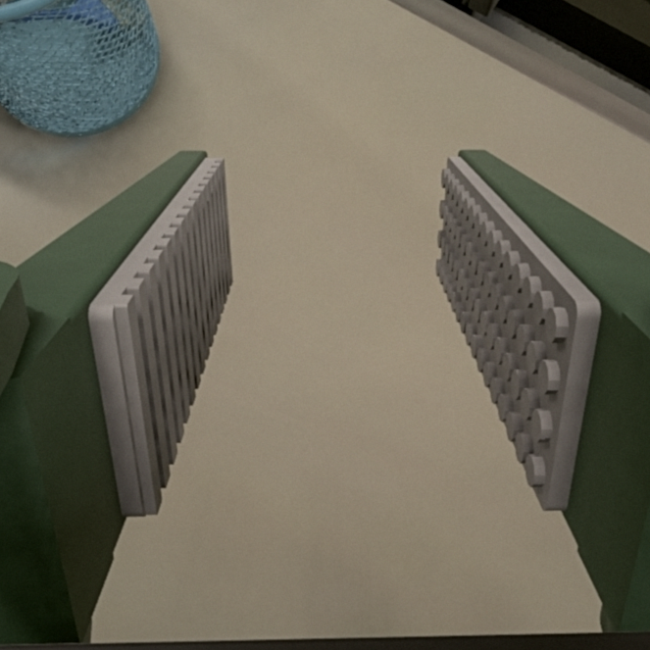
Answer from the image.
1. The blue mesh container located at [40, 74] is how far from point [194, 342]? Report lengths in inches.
9.5
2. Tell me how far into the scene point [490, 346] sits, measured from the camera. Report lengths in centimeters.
8.4
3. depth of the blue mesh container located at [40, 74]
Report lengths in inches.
11.3
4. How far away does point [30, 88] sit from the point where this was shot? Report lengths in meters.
0.296
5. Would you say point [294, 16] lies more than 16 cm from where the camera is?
Yes.
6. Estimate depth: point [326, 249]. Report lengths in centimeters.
32.8
